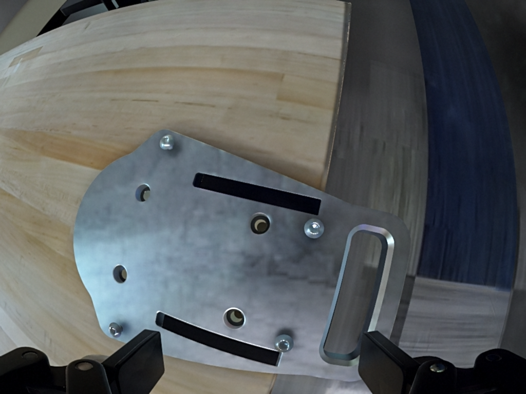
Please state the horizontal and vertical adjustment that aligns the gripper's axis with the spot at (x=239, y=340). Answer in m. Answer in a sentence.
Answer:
To line the gripper up with the spot at (x=239, y=340) in its own frame, it should move 0.016 m to the left and 0.024 m down.
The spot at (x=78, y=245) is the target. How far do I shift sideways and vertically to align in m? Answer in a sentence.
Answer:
Move 0.168 m to the left and 0.035 m up to align with the spot at (x=78, y=245).
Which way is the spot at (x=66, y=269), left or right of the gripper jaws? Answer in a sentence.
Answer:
I'd say left.
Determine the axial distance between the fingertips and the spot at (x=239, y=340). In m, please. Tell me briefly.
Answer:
About 0.058 m along the axis.
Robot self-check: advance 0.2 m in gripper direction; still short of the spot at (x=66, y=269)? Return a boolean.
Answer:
False
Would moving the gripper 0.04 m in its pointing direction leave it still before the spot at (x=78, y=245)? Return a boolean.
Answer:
True
